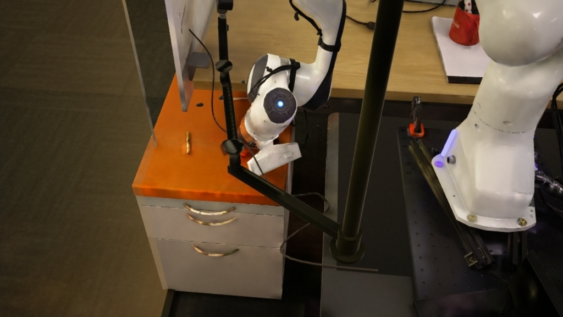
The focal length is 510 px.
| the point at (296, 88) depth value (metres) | 1.1 |
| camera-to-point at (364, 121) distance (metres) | 0.7 |
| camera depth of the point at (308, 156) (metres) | 2.2 |
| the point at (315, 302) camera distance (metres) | 1.6 |
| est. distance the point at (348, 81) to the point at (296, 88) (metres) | 0.2 |
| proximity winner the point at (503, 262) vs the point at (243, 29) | point at (503, 262) |
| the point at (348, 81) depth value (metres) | 1.3 |
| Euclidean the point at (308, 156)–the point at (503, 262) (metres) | 1.3 |
